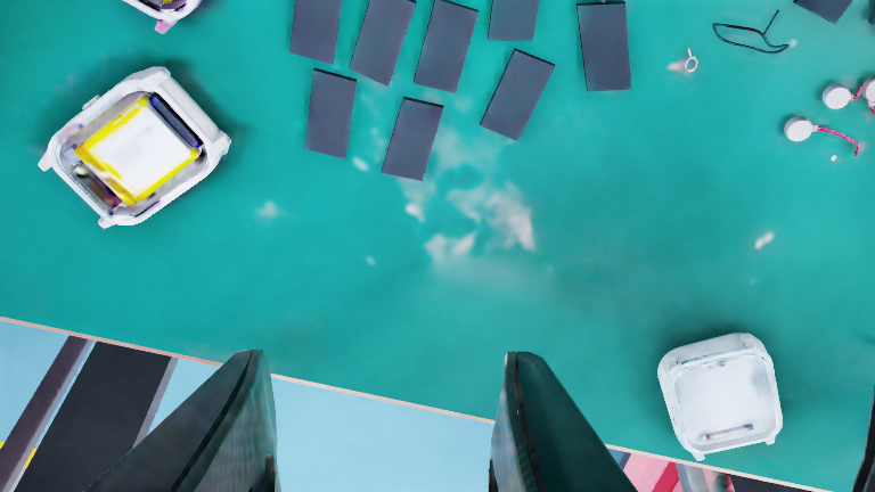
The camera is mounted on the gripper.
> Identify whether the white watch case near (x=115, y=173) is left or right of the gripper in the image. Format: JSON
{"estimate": "left"}
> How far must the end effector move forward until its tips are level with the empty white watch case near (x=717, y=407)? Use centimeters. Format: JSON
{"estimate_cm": 14.2}
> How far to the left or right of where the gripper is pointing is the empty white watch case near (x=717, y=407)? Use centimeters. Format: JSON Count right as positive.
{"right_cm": 10.3}
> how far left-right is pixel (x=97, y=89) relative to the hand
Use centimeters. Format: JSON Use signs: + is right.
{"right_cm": -9.3}
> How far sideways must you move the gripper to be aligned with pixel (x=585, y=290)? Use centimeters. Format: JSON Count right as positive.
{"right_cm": 5.6}
